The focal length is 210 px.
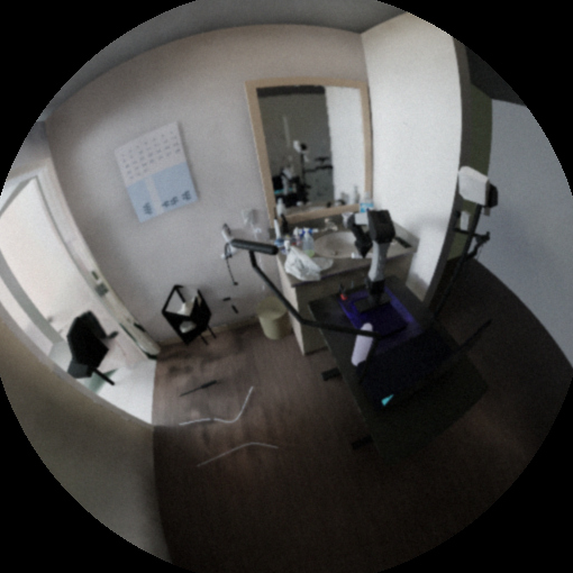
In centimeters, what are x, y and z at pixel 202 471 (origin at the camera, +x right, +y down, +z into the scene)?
(-60.2, 133.0, 97.9)

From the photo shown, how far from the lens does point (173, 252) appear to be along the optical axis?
136.2 cm

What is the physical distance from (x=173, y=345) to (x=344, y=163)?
2295mm

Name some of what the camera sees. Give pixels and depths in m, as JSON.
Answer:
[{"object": "countertop", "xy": [337, 266], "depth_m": 1.142}, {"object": "trash bin", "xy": [275, 315], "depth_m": 1.672}, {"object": "black rectangular panel", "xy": [416, 369], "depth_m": 0.661}, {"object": "black laundry hamper", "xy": [197, 316], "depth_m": 1.522}, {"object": "white towel", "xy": [298, 258], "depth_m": 1.099}]

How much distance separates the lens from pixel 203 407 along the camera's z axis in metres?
1.391

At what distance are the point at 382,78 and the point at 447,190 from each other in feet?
2.885

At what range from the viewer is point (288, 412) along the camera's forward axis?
1.319m

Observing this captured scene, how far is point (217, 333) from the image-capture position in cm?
197.9

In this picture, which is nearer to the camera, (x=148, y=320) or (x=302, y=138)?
(x=302, y=138)

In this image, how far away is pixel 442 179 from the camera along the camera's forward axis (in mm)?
787

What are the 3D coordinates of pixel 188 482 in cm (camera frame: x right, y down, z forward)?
(-71.4, 142.4, 89.4)

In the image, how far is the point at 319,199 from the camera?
1408mm

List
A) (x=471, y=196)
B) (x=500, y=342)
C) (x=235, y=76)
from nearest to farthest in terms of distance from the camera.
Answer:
1. (x=471, y=196)
2. (x=235, y=76)
3. (x=500, y=342)

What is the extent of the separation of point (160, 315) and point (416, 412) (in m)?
2.011

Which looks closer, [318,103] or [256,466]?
[318,103]

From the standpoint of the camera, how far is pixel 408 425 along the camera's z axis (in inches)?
22.16

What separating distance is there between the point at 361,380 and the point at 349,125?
5.033ft

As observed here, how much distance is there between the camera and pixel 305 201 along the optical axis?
1.395m
